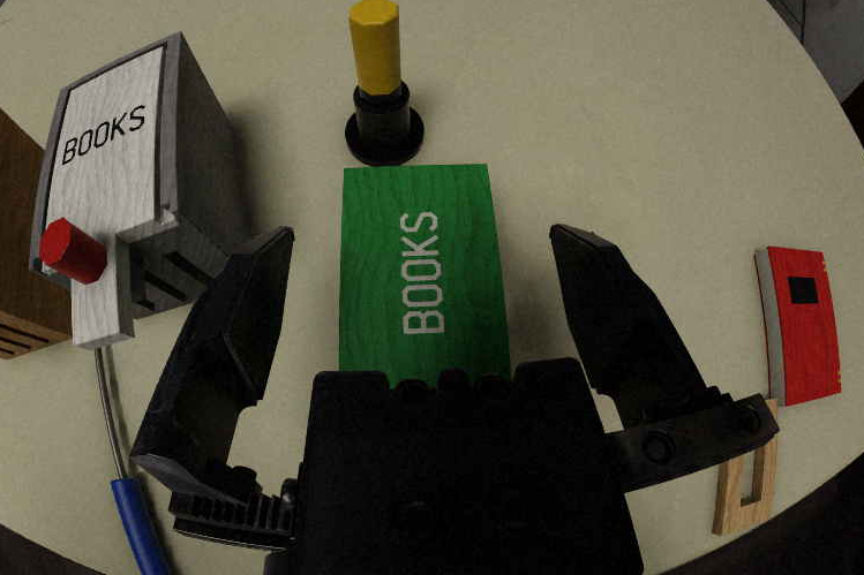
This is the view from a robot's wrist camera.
Which way, and how far, should the hand shift sideways to be centered on the spot at (291, 129) in inches? Roughly is fine.

left 3 inches

The yellow cylinder — how far ahead of the fingertips along the approach axis in inches? Roughly is fine.

3 inches

Are you pointing at the yellow cylinder closely enough that the miss is under 0.6 inches?

no

gap between jaw tips and the grey crate at (220, 222) in inches? Roughly is fine.

4 inches

Do you need to move left to be aligned with the spot at (17, 250)?

yes

